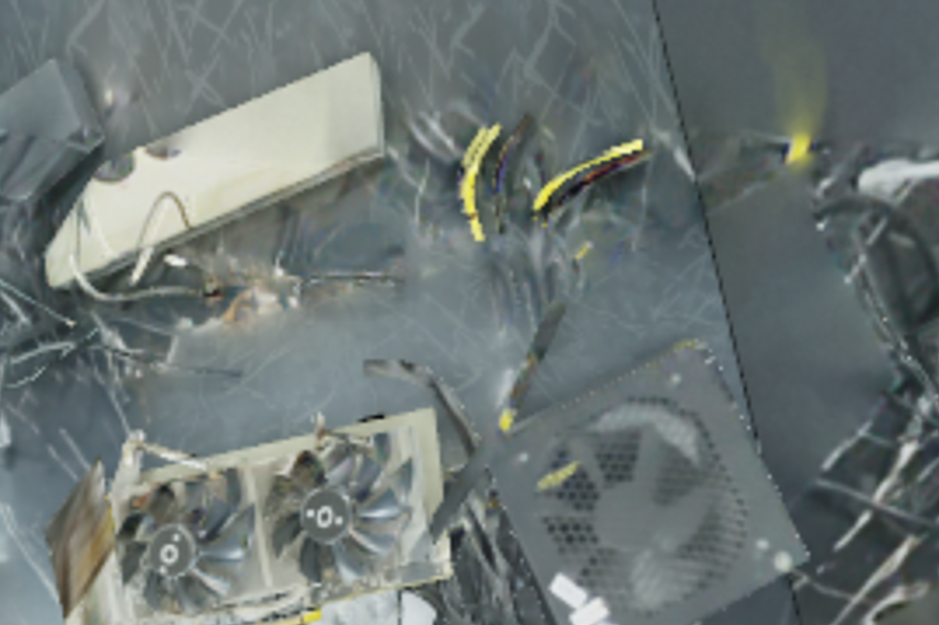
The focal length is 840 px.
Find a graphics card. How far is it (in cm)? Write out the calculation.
Pixel: (368, 490)
Edges: (57, 593), (439, 448)
Size in the image = √((439 - 57)² + (593 - 448)²) = 409 px
Real size ≈ 26.4 cm
Distance = focal length × real size / size in the image = 840 × 26.4 / 409 = 54.2 cm
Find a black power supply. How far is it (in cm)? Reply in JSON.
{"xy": [609, 483], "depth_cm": 51.4}
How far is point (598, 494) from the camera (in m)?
0.51
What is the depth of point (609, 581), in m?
0.50
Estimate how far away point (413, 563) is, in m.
0.53
